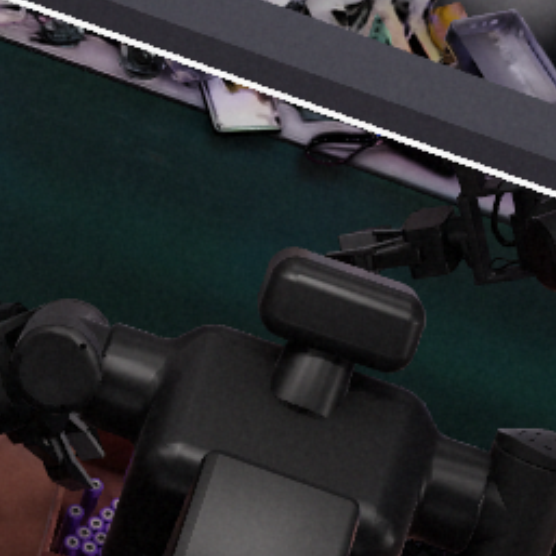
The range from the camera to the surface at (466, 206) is 445cm.
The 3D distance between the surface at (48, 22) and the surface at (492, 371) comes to 66cm.
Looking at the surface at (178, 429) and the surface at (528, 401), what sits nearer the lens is the surface at (178, 429).
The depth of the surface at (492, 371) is 483cm.
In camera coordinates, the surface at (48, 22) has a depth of 496cm.
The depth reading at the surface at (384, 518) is 391cm.
